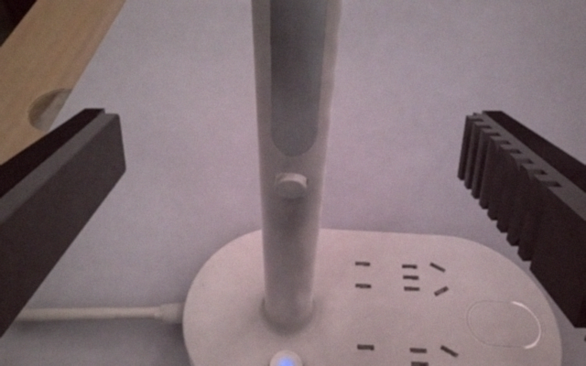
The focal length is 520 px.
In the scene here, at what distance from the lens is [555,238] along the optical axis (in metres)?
0.06

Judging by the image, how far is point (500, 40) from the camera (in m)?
0.44

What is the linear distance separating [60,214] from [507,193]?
0.206ft

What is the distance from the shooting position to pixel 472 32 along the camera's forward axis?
0.45 meters

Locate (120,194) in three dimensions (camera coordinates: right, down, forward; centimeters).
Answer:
(-10.9, 0.7, 32.9)

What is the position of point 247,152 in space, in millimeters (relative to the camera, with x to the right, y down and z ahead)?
(-31, -21, 355)

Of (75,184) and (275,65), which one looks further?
(275,65)

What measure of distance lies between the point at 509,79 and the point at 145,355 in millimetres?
329

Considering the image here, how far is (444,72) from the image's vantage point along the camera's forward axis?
1.351 ft

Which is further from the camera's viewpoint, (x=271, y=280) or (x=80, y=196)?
(x=271, y=280)

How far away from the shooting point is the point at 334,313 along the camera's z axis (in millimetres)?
248

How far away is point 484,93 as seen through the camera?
0.40m

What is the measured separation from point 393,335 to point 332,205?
0.10 meters

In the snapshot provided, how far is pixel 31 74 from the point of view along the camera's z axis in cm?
43.0

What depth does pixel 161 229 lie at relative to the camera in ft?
1.03

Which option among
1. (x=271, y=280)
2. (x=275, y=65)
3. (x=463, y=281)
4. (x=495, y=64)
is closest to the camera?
(x=275, y=65)

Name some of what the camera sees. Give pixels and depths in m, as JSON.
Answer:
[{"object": "power cord", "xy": [89, 316], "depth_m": 0.259}]

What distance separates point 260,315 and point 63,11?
1.261 ft
